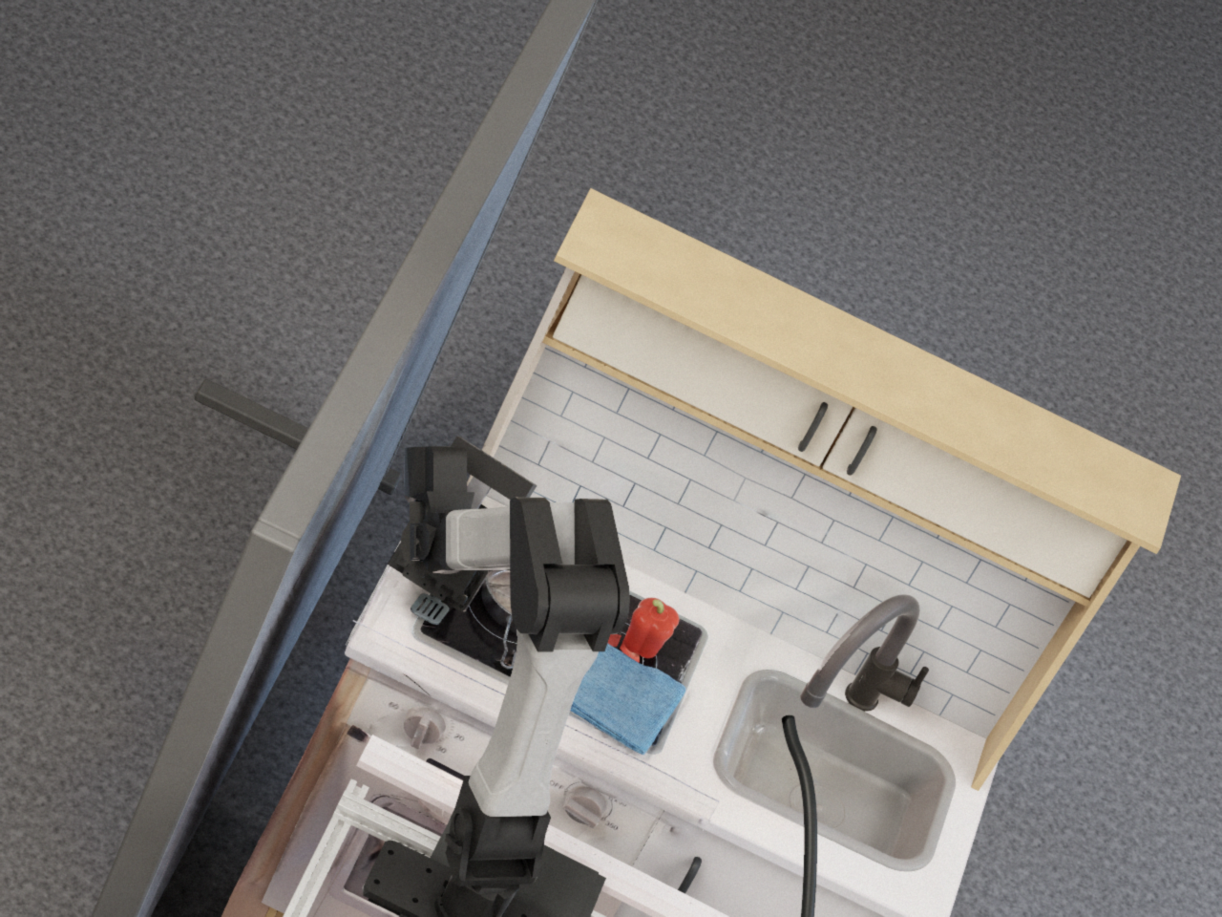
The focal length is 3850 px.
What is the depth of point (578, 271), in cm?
367.1
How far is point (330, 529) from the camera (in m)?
4.149
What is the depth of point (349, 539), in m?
4.793
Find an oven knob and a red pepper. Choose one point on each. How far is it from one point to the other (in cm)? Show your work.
Oven knob: pixel (585, 800), depth: about 386.6 cm
Red pepper: pixel (650, 636), depth: about 391.8 cm
Gap across the image: about 17.5 cm
Depth gap = 391.8 - 386.6 = 5.2 cm
Straight-line distance = sqrt(gap across the image^2 + depth gap^2) = sqrt(17.5^2 + 5.2^2) = 18.3 cm
